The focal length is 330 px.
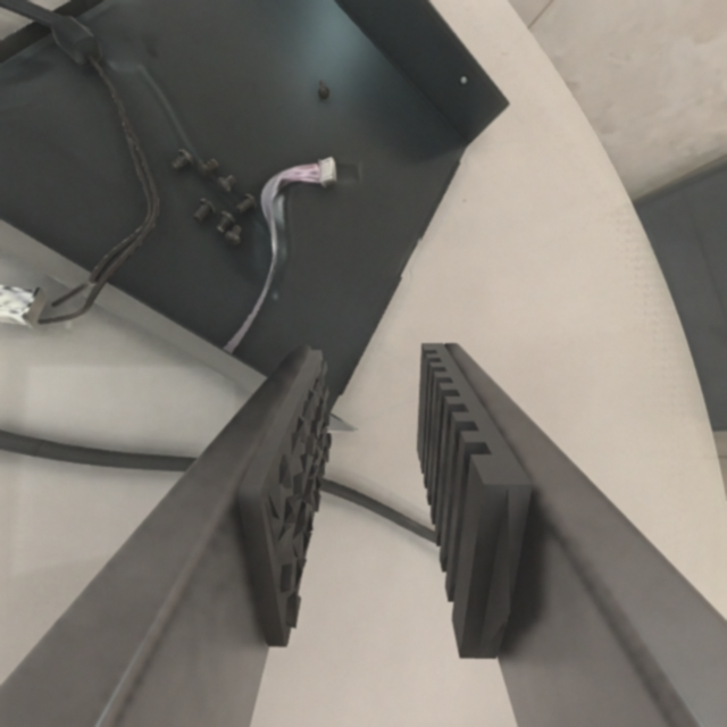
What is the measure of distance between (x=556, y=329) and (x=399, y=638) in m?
0.229

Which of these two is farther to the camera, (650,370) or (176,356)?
(650,370)

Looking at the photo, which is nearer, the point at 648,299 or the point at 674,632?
the point at 674,632

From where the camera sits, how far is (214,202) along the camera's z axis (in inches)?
5.88

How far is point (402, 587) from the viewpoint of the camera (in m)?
0.165

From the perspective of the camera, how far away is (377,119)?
20.3 cm

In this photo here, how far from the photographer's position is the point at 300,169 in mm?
168

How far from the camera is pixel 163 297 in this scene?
13.4 cm

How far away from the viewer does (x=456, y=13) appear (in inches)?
10.25

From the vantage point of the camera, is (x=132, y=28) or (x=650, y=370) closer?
(x=132, y=28)

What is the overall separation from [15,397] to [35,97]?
11.2 centimetres

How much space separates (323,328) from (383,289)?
0.045 metres

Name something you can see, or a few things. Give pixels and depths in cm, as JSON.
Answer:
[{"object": "black power cord", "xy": [47, 446], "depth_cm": 10.9}, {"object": "short cable", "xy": [275, 184], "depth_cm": 16.0}]

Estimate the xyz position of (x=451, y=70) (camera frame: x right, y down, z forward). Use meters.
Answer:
(0.054, -0.181, 0.206)

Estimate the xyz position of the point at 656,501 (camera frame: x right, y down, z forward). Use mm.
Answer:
(254, 120, 289)

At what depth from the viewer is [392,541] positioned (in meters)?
0.167

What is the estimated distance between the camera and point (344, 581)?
0.152 m

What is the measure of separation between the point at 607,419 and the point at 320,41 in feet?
1.089
